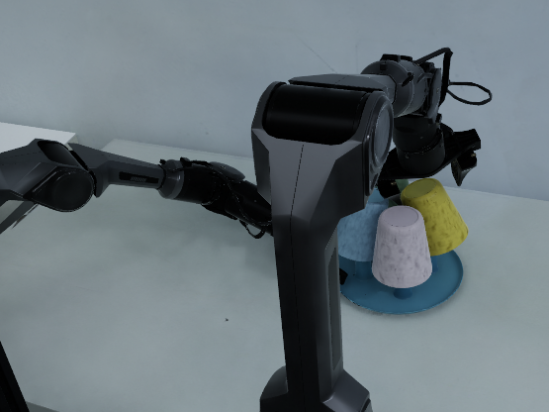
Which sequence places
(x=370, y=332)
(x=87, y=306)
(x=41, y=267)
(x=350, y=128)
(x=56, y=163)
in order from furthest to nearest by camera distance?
1. (x=41, y=267)
2. (x=87, y=306)
3. (x=370, y=332)
4. (x=56, y=163)
5. (x=350, y=128)

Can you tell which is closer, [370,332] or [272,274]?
[370,332]

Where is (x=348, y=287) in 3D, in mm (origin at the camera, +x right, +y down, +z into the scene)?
(104, 114, 1047)

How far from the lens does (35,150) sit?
0.945 m

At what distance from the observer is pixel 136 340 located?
1.007 metres

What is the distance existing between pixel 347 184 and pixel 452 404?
0.431m

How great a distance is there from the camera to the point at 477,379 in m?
0.894

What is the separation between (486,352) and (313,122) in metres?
0.505

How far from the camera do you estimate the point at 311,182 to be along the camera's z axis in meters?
0.543

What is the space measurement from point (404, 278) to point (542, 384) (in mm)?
205

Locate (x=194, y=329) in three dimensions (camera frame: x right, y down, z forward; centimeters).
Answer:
(-10.8, 16.6, 101.4)

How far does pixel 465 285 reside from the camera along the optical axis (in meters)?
1.033

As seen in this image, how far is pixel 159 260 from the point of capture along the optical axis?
1145 mm

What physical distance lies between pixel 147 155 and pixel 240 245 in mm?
354

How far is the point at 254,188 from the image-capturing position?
1100 mm

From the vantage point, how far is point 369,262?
1045 millimetres

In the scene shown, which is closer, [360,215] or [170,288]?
[360,215]

